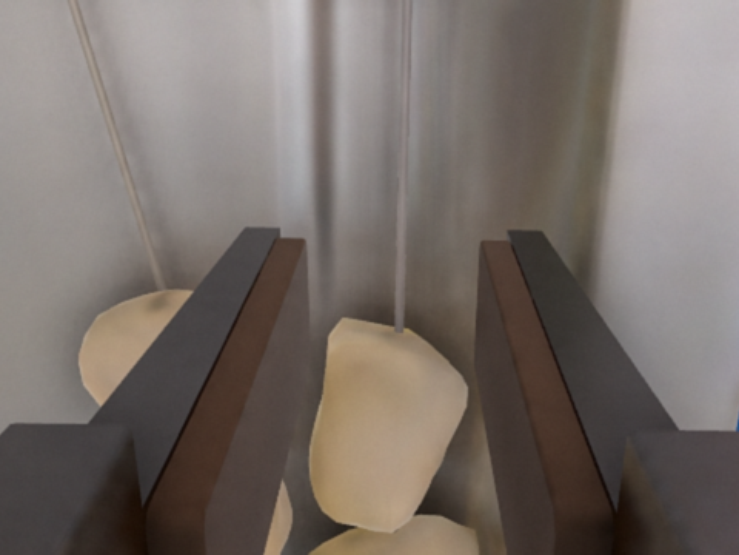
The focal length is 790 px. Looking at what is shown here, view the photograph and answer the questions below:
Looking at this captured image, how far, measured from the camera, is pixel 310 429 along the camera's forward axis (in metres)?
0.158

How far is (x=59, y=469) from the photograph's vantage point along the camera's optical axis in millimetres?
36

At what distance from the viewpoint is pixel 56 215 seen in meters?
0.142

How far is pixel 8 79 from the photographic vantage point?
134 mm

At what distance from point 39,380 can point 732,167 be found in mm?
128

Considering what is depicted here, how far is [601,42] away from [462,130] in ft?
0.168

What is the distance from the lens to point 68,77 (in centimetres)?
13.4

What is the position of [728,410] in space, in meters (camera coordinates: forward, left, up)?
(0.098, -0.046, -0.017)

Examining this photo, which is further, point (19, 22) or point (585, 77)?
point (19, 22)

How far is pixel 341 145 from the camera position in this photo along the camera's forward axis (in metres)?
0.138

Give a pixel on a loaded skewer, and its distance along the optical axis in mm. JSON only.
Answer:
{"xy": [373, 435], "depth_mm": 137}

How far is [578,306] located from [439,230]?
0.078m

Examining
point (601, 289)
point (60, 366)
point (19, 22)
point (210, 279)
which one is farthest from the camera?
point (60, 366)

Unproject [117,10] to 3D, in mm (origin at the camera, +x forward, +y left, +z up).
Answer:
(129, 41, 43)

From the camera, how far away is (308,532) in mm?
167

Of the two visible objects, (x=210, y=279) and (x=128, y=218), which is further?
(x=128, y=218)

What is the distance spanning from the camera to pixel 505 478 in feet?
0.198
